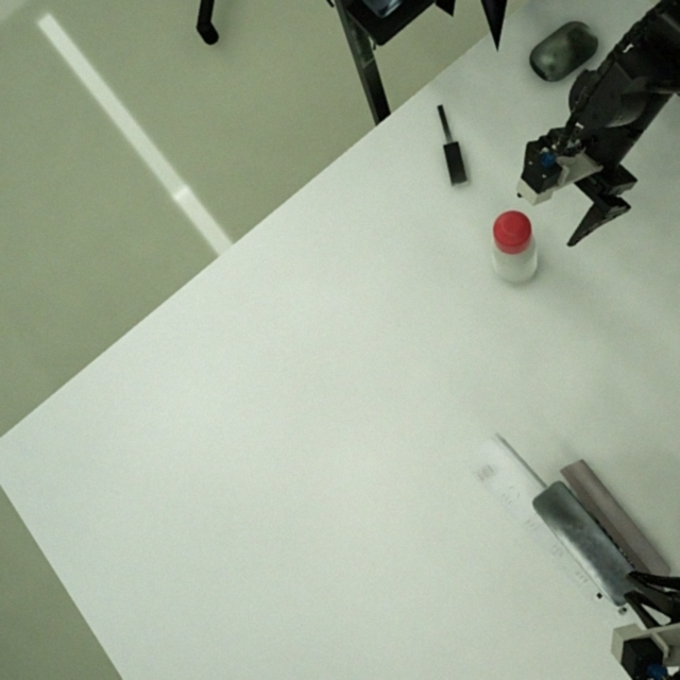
What is the distance between the camera and the bottle at (510, 265)?
Somewhere near 45 in.
What is the distance between the camera and the grey upright container at (588, 533)?
Somewhere near 40 in.
What is the distance between the camera and the pinkish-brown flat slab at (604, 505)?
Somewhere near 41 in.
What is the distance between the camera and the point at (619, 434)?
Somewhere near 45 in.
What is the distance between the camera and the point at (592, 499)?
Somewhere near 40 in.
What is the distance between the camera and the point at (179, 638)?
Somewhere near 48 in.
